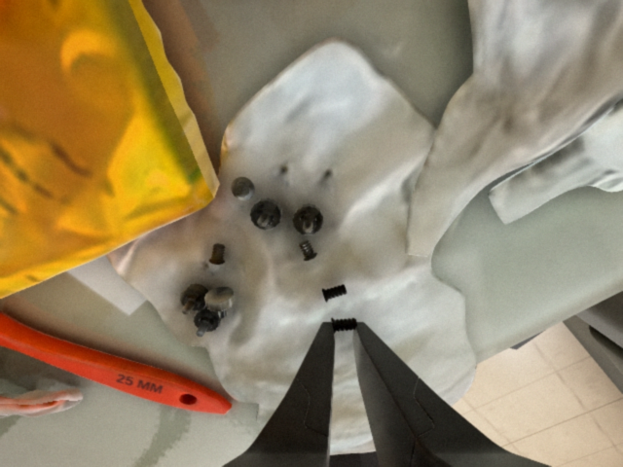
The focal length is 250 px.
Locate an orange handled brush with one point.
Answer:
(103, 374)

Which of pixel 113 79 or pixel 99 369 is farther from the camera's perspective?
pixel 99 369

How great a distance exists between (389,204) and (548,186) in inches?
2.22

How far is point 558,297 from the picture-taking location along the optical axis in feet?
0.381

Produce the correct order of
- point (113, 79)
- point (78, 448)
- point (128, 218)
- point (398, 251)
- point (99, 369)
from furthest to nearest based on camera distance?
point (78, 448) → point (99, 369) → point (398, 251) → point (128, 218) → point (113, 79)

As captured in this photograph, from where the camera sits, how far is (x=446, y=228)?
99 mm

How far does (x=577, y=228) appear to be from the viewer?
0.103 metres

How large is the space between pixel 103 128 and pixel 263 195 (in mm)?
48

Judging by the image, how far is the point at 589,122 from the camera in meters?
0.076

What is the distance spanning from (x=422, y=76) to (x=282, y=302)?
3.93 inches

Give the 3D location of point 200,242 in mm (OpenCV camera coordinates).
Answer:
(-46, 4, 103)

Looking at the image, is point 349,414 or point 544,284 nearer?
point 544,284

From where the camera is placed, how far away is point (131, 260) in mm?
105

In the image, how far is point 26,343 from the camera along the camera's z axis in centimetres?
11.6

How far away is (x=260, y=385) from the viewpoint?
0.433 ft

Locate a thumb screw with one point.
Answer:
[267,217]

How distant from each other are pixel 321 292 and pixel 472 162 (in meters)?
0.076

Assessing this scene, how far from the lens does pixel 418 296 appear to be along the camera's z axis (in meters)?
0.111

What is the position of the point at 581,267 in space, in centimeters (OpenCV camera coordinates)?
(11.8, 1.5, 11.0)

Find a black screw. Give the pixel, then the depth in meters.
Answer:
[353, 323], 0.099 meters
